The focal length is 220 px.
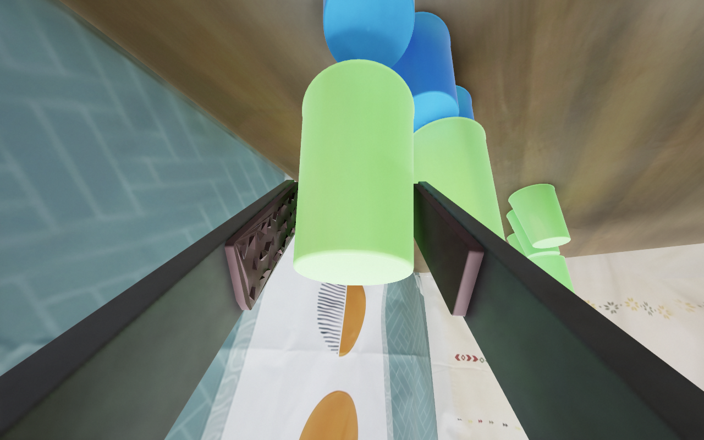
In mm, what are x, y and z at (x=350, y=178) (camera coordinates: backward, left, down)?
(-69, 0, -13)

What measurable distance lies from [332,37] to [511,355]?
136 mm

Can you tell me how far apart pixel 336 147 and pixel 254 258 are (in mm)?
45

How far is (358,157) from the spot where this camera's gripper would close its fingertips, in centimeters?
2.9

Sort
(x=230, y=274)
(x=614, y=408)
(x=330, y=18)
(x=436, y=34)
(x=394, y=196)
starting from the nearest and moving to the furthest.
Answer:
(x=614, y=408) → (x=230, y=274) → (x=394, y=196) → (x=330, y=18) → (x=436, y=34)

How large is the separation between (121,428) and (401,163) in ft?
0.274

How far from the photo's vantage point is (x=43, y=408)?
0.064 ft

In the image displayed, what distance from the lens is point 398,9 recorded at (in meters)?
0.096

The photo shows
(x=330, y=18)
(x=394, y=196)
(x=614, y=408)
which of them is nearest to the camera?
(x=614, y=408)

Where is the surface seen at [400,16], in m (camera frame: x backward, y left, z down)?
(-0.098, -0.022, -0.092)

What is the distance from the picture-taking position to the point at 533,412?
0.032 metres

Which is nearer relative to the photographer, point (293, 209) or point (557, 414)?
point (557, 414)

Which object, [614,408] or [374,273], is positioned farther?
[374,273]

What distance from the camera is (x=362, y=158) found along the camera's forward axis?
72 mm

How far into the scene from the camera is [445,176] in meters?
0.126

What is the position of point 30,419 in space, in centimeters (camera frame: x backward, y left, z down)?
(-1.9, 2.8, 1.7)

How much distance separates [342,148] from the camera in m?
0.074

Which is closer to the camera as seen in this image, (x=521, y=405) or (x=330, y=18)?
(x=521, y=405)

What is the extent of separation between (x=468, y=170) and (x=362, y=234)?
0.312 feet

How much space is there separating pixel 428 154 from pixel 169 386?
0.146 metres

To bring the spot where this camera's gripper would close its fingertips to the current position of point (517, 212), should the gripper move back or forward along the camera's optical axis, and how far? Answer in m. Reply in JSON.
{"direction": "forward", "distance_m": 0.244}

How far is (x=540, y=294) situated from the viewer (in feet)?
0.104

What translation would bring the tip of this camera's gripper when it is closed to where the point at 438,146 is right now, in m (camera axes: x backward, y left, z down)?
(-0.037, -0.052, -0.038)

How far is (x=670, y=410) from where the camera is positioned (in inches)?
0.75

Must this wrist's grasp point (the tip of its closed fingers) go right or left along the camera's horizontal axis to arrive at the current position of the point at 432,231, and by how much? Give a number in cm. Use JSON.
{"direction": "right", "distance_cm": 2.3}

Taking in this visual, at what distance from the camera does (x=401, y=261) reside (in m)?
0.065

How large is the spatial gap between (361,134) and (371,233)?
0.037m
